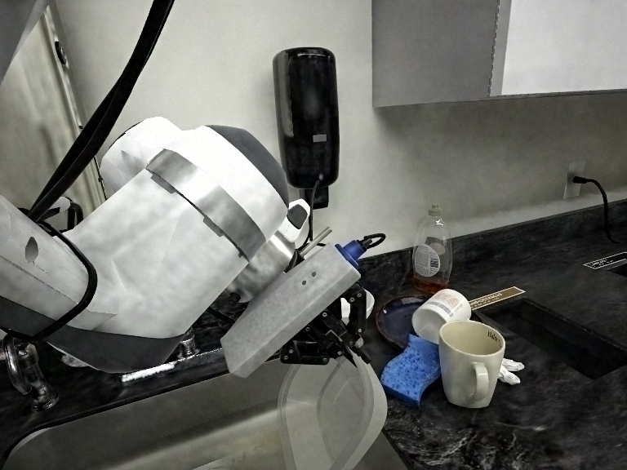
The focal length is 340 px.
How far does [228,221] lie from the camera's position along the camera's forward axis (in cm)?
21.1

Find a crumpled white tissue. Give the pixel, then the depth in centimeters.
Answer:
[511, 378], 56.8 centimeters

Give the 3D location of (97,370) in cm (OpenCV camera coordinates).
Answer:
(-42.2, 26.6, 66.9)

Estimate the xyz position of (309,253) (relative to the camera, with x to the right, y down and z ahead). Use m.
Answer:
(-0.011, 0.043, 0.804)

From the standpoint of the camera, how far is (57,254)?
0.14 m

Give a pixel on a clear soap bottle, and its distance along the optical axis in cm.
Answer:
(427, 271), 85.2 cm

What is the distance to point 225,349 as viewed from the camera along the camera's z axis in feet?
0.96

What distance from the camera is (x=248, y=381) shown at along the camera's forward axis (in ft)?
2.22

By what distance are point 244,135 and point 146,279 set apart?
112mm

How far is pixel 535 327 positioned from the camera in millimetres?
819

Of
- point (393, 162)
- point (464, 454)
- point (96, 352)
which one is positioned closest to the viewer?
point (96, 352)

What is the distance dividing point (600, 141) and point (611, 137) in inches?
1.99

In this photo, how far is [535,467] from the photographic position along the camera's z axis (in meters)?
0.44

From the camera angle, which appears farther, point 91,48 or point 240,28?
point 240,28

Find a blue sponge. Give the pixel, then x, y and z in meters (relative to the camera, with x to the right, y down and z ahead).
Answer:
(402, 373), at (0.149, 0.231, 0.570)

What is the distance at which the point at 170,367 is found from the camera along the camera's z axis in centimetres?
64.4

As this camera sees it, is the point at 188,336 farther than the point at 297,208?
Yes

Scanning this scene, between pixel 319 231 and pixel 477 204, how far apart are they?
0.48 m

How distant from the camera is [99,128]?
0.434 ft

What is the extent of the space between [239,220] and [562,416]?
0.58 meters

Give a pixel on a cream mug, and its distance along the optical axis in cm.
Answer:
(462, 339), 57.6 cm
